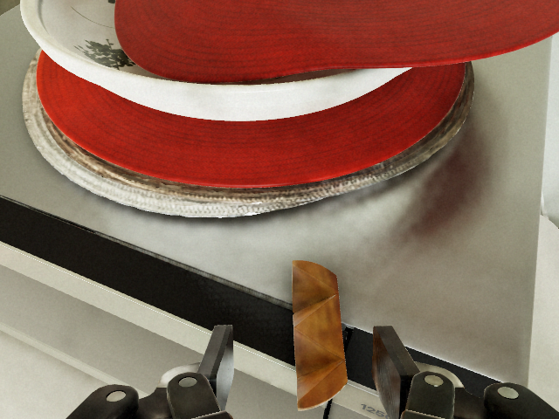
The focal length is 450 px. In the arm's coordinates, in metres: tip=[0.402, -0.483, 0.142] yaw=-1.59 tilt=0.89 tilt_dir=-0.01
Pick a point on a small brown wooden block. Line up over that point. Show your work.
Small brown wooden block: pixel (312, 357)
Going straight down, the gripper lands at: (299, 386)
Error right in the image: about 0.006 m
Error up in the image: about 0.013 m
Image right, in the arm's axes = (cos(yaw), sin(yaw)) = (cos(-1.59), sin(-1.59)) = (-0.019, -1.000)
Image up, in the arm's axes = (-sin(yaw), cos(yaw)) = (1.000, -0.019)
Move = error right * image right + error up * image up = 0.006 * (-0.019, -1.000) + 0.013 * (1.000, -0.019) = (0.013, -0.006) m
New position = tip + move = (0.402, -0.483) + (0.013, -0.006) = (0.415, -0.489) m
Length of the move = sqrt(0.013^2 + (-0.006)^2) = 0.014 m
Already lined up (within 0.02 m)? 0.014 < 0.02, so yes
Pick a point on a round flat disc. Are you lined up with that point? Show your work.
Round flat disc: pixel (195, 209)
Going straight down, the gripper lands at: (299, 386)
Error right in the image: about -0.064 m
Error up in the image: about 0.113 m
Image right, in the arm's axes = (cos(yaw), sin(yaw)) = (cos(-1.59), sin(-1.59)) = (-0.019, -1.000)
Image up, in the arm's axes = (-sin(yaw), cos(yaw)) = (1.000, -0.019)
Move = error right * image right + error up * image up = -0.064 * (-0.019, -1.000) + 0.113 * (1.000, -0.019) = (0.114, 0.062) m
New position = tip + move = (0.402, -0.483) + (0.114, 0.062) = (0.516, -0.421) m
Length of the move = sqrt(0.114^2 + 0.062^2) = 0.130 m
Lined up (within 0.02 m)? 0.130 >= 0.02, so no
